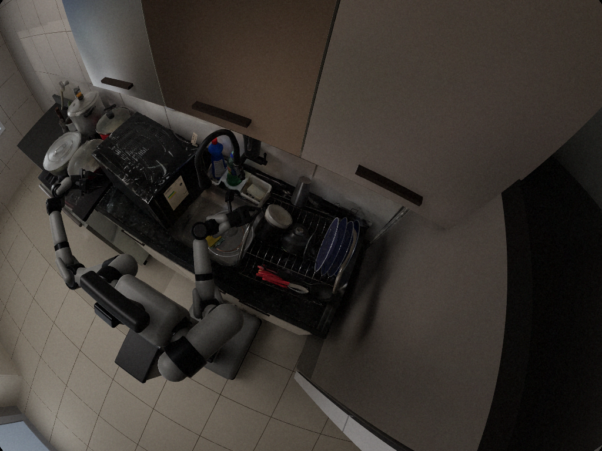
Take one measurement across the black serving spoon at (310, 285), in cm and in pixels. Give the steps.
Physical span ~ 26.4 cm
Edges: (274, 267), (333, 297)
Apparent span = sqrt((333 - 274)**2 + (297 - 267)**2) = 66 px
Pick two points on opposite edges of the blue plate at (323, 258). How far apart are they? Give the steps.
Physical span ~ 21.0 cm
Edges: (318, 270), (338, 219)
Apparent span = sqrt((338 - 318)**2 + (270 - 219)**2) = 55 px
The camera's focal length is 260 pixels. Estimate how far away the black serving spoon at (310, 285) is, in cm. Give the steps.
Distance from the camera = focal length * physical span / apparent span = 260 * 26.4 / 66 = 104.0 cm
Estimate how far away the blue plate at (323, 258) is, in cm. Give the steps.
Distance from the camera = focal length * physical span / apparent span = 260 * 21.0 / 55 = 99.3 cm
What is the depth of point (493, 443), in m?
0.173
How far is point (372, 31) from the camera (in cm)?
26.5
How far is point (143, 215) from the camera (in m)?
1.074
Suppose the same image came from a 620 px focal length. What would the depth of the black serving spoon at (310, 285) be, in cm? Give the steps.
Distance from the camera = focal length * physical span / apparent span = 620 * 26.4 / 66 = 248.0 cm
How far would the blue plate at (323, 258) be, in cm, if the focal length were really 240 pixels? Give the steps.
Distance from the camera = focal length * physical span / apparent span = 240 * 21.0 / 55 = 91.6 cm
